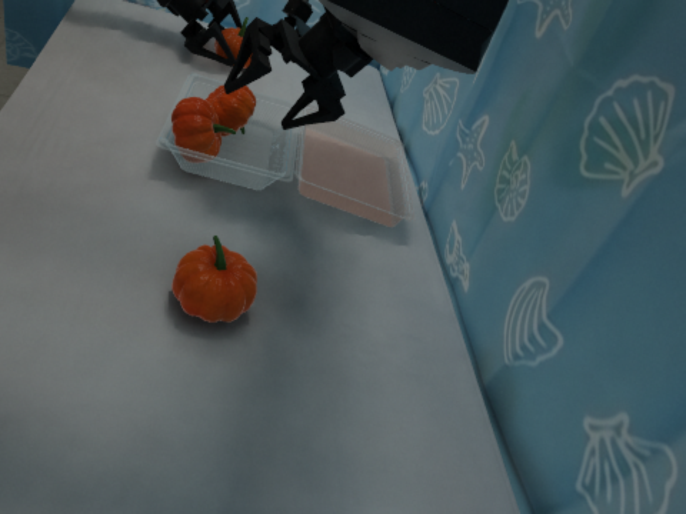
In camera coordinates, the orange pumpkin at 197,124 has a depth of 0.73 m.
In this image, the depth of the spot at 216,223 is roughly 0.72 m.
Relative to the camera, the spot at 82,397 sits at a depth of 0.49 m.
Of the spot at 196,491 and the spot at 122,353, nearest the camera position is the spot at 196,491.
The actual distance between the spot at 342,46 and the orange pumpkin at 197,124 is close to 0.22 m.
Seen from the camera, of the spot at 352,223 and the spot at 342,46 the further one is the spot at 352,223.
